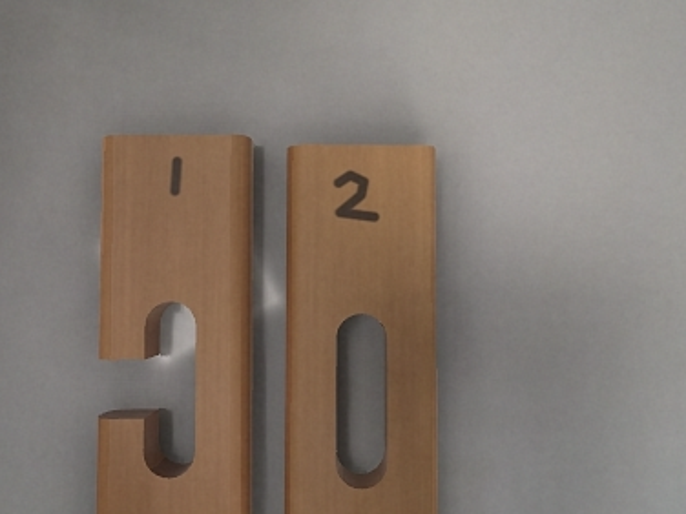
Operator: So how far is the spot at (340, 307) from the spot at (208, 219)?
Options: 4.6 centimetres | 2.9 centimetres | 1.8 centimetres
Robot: 2.9 centimetres
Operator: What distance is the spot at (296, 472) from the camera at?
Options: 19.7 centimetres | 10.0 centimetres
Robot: 10.0 centimetres
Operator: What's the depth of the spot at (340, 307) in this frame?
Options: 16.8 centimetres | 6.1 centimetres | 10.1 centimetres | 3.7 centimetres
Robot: 10.1 centimetres
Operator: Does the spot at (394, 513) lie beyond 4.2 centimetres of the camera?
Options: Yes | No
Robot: Yes
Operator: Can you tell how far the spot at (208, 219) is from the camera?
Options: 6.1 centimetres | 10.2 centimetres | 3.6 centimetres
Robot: 10.2 centimetres
